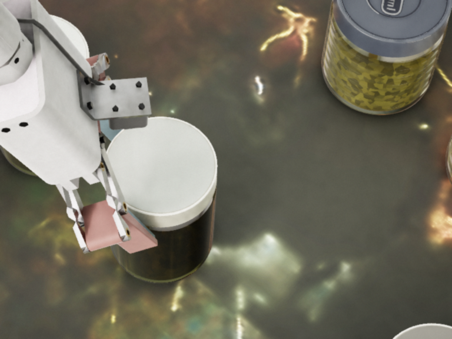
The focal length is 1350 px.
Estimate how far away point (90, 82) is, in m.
0.828
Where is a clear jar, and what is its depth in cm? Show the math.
Location: (370, 95)
Endpoints: (323, 51), (433, 73)
Apparent span = sqrt((433 - 323)^2 + (73 - 51)^2) = 112 px
Physical span: about 8.8 cm
Depth = focal length * physical span / apparent span = 1350 * 8.8 / 112 = 106.1 cm
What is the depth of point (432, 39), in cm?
100.4
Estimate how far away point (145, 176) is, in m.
0.902
